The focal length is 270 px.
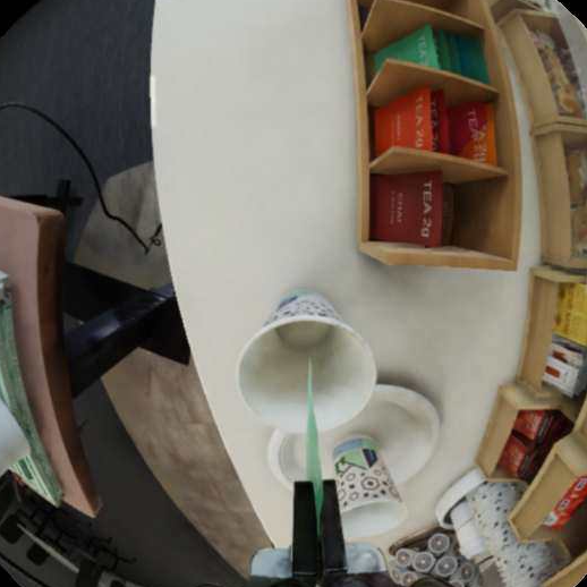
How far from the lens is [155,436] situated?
1425 millimetres

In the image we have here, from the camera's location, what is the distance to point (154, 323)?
0.700 metres

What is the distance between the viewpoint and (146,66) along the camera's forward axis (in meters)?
0.874

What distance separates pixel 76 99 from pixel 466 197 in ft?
5.927

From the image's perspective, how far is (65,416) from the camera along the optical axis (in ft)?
0.934

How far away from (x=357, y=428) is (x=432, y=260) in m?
0.244

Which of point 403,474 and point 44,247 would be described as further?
point 403,474

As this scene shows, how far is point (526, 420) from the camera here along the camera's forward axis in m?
0.248

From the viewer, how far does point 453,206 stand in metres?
0.227

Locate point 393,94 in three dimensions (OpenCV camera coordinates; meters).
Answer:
(0.084, -0.169, 0.179)

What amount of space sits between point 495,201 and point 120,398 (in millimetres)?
1839

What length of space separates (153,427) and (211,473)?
49.4 centimetres

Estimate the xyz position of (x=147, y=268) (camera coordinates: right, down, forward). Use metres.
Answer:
(-0.672, -0.121, 1.142)

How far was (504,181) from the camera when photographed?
5.95 inches

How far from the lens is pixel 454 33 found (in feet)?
0.427

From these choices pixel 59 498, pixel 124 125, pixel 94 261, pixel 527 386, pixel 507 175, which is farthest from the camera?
pixel 94 261
